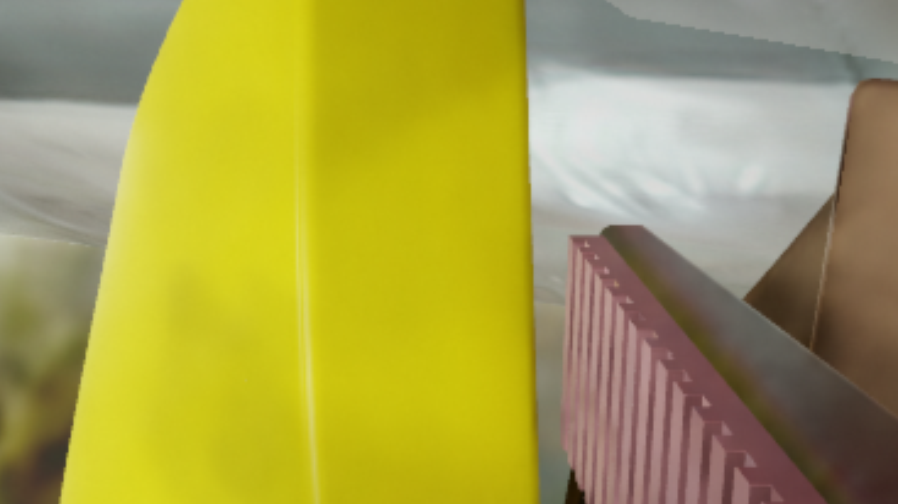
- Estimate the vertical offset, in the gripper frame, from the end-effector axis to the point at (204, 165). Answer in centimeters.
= 1.2 up
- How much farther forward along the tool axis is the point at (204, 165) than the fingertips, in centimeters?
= 1.8
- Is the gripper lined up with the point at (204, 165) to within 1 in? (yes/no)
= Yes
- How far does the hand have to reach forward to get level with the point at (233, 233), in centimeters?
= 0.8
